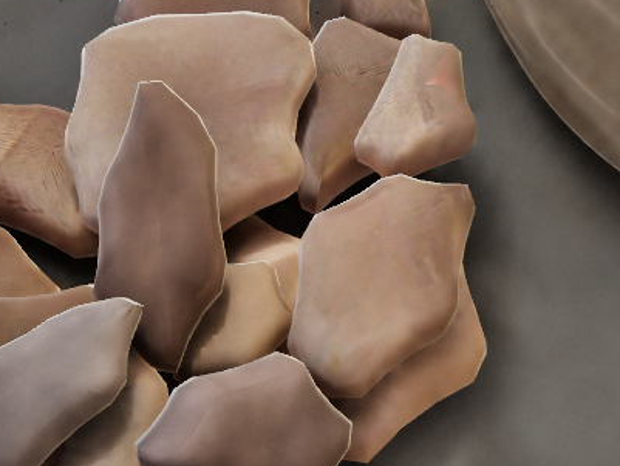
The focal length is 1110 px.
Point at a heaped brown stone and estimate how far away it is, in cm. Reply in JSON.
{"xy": [359, 307], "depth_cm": 16.2}
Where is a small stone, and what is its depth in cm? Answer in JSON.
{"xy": [76, 353], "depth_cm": 14.8}
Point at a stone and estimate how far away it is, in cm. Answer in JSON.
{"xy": [220, 429], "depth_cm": 14.7}
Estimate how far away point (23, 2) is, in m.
0.230
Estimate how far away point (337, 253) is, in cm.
16.7
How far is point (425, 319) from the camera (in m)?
0.163
